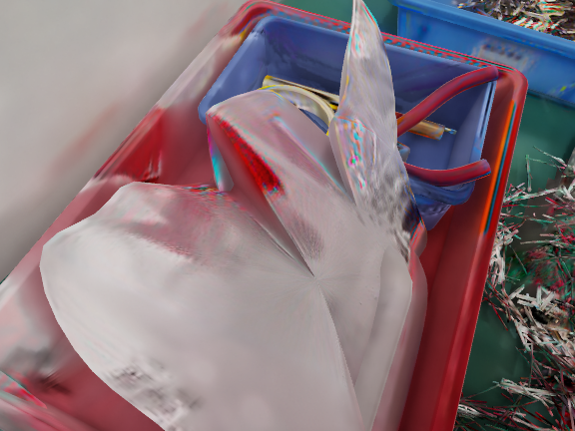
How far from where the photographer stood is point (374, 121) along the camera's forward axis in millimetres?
257

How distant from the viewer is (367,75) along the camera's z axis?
25.0 cm

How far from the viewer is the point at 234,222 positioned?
246 mm

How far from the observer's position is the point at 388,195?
284mm

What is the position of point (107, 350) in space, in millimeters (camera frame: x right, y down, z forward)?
(-76, 57, 193)

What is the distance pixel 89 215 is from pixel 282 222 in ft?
0.43

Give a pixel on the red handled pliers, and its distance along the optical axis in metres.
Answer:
(455, 86), 0.353 metres

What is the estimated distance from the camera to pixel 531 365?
29.2 cm

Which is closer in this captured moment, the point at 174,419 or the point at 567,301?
the point at 174,419

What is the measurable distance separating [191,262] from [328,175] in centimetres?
9.6

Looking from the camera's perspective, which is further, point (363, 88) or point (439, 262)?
point (439, 262)

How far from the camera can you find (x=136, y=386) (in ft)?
0.61

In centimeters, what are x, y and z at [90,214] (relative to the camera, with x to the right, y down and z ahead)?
(-12.5, -0.1, 28.8)

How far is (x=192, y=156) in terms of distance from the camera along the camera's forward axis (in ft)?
1.24

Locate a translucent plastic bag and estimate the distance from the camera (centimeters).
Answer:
(271,311), 20.7 centimeters

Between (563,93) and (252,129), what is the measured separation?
1.093 ft

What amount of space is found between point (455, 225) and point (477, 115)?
0.279ft

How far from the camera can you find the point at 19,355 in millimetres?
263

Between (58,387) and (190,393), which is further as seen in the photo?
(58,387)
